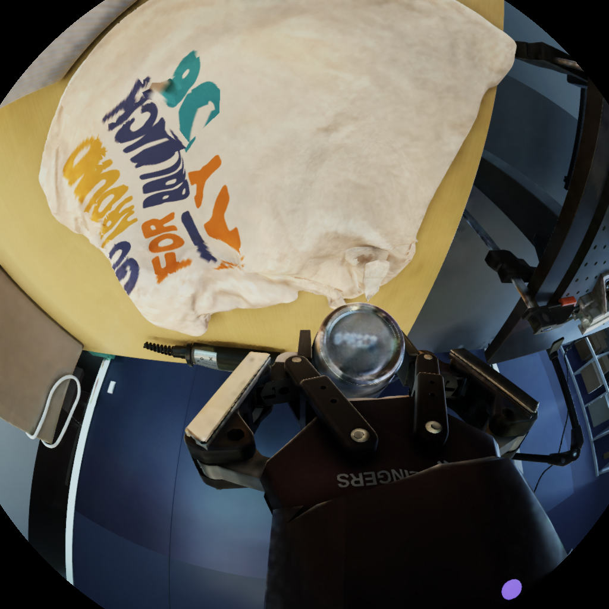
From this vantage point, how far off is the white rope handle seen at (46,410) (cm)? Round it.
Approximately 29 cm
From this vantage point, how far off is the spot at (481,261) (cm)? Round it.
Approximately 122 cm
From this vantage point, how far off is the spot at (121,192) (cm)? Round it.
Approximately 18 cm
From this vantage point, how far off is the spot at (207,54) (cm)? Round it.
Approximately 10 cm
From this vantage point, how far off is the spot at (24,286) (cm)? Round it.
Approximately 29 cm
